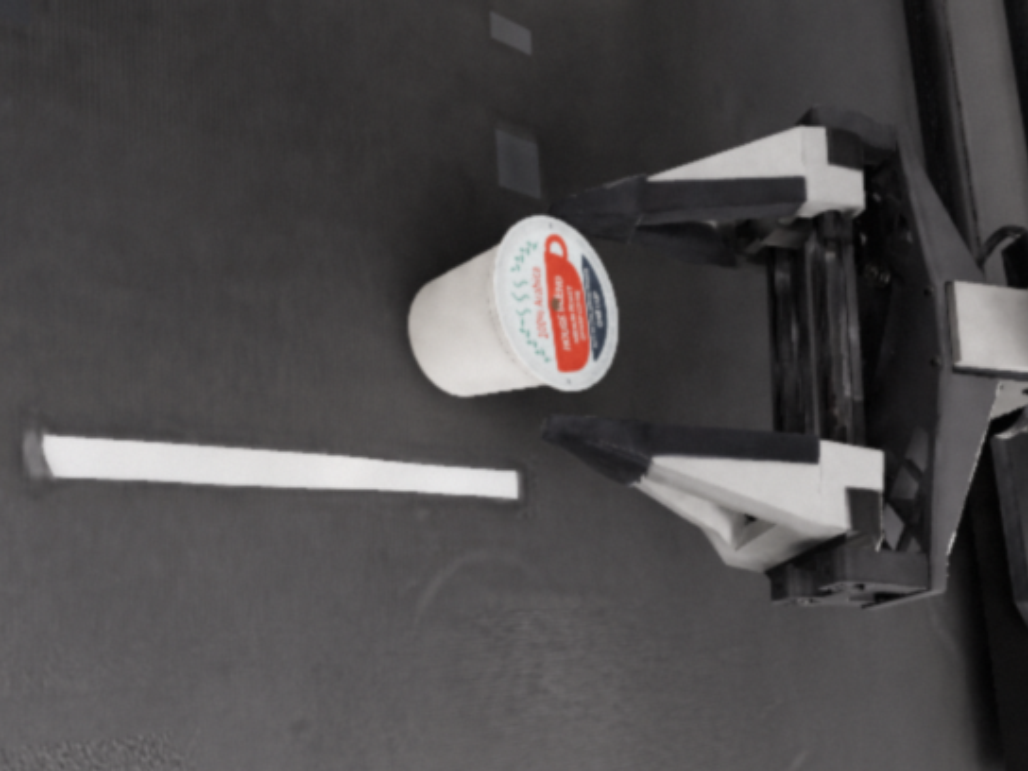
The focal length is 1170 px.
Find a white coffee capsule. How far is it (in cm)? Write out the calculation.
Pixel: (475, 308)
Opposite edges: (434, 384), (604, 270)
Size in pixels = √((604 - 434)² + (384 - 270)²) = 205 px
Real size ≈ 6.0 cm
Distance = focal length · real size / size in pixels = 1170 · 6.0 / 205 = 34.2 cm
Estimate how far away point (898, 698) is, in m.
0.530
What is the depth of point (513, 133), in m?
0.397
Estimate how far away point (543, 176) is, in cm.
40.5
